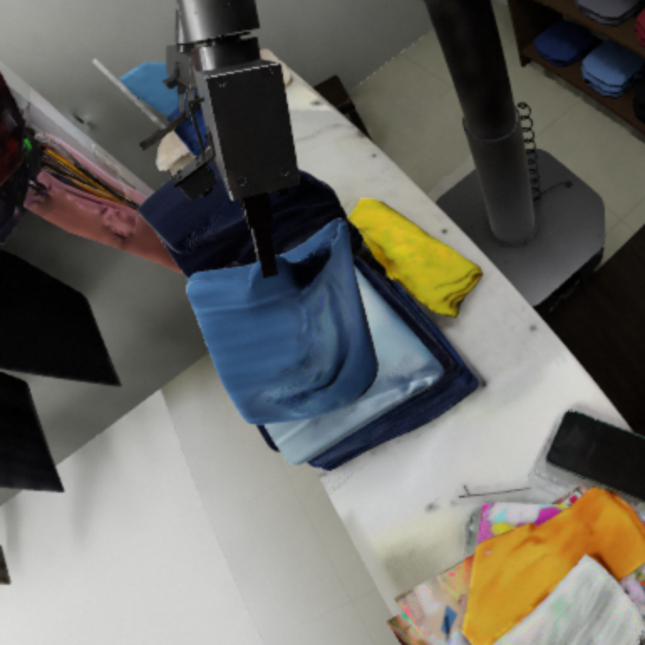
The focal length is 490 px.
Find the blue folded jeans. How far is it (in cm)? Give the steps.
Position in the image: (280, 319)
Endpoints: (212, 362), (363, 304)
Apparent span = √((363 − 212)² + (362 − 304)²) = 162 px
Actual span ≈ 15.1 cm
Depth = focal length × actual span ÷ apparent span = 490 × 15.1 ÷ 162 = 45.7 cm
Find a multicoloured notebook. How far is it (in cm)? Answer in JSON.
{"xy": [503, 518], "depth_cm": 52.5}
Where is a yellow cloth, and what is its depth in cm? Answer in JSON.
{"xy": [426, 255], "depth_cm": 74.1}
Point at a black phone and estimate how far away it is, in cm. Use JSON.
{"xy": [630, 464], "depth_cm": 46.8}
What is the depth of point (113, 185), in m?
1.407
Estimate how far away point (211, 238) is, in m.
0.616
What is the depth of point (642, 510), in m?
0.442
